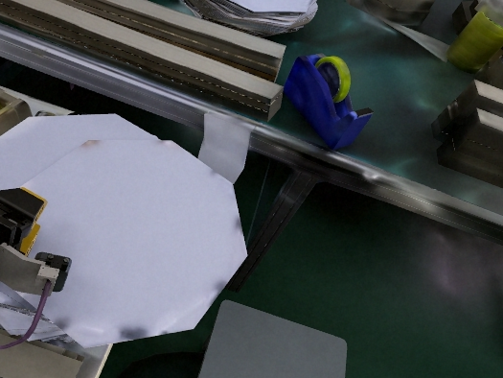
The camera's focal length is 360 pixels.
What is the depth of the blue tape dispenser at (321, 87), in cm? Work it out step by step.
Real size ≈ 21.0 cm
Edges: (298, 56), (357, 135)
Size in the image = sqrt((357 - 298)^2 + (135 - 56)^2) = 99 px
Distance from the camera = focal length * real size / size in the image = 360 * 21.0 / 99 = 76.4 cm
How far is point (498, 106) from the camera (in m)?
0.799
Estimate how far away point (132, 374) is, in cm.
108.2
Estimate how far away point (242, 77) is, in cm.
74.6
